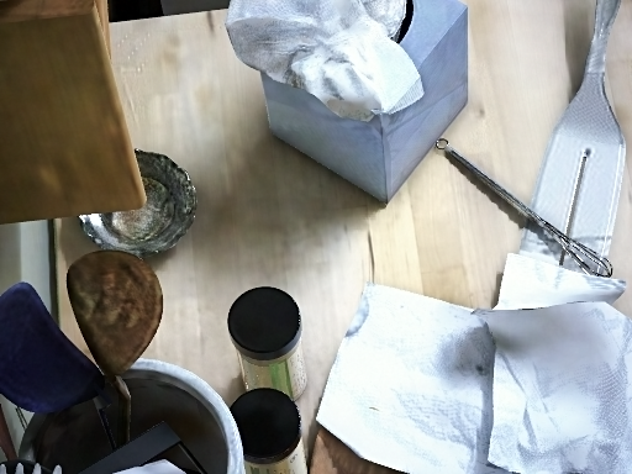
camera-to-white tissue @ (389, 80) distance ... 1.36 metres.
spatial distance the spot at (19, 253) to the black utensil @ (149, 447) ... 0.20 metres.
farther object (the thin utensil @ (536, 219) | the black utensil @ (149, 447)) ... The thin utensil.
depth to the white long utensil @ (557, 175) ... 1.47 metres.
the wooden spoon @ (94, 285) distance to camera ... 1.17 metres.
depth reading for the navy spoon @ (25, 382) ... 1.17 metres.
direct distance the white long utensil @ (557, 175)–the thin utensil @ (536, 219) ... 0.05 metres.
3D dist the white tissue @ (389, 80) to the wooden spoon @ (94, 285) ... 0.30 metres.
